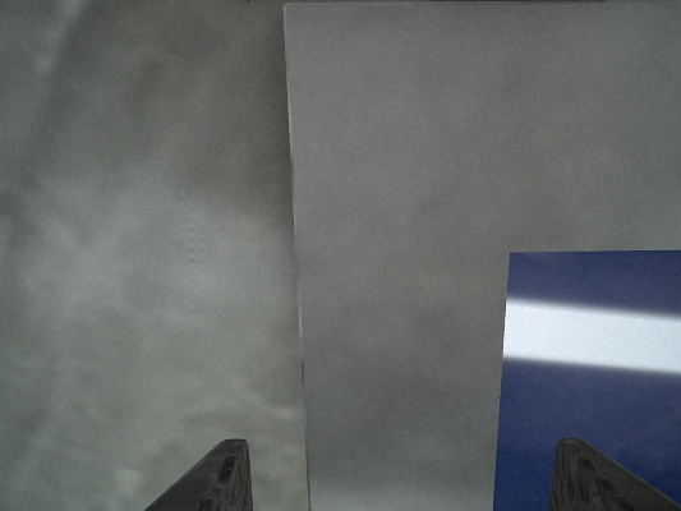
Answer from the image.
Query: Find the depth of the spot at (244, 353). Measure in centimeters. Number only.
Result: 12.9
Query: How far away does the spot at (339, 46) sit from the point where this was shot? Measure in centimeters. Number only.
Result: 7.7
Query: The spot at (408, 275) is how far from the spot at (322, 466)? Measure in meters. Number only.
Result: 0.025
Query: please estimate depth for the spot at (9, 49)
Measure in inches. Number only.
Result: 4.4
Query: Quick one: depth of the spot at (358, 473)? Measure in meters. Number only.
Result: 0.098
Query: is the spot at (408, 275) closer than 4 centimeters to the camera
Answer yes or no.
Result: No.
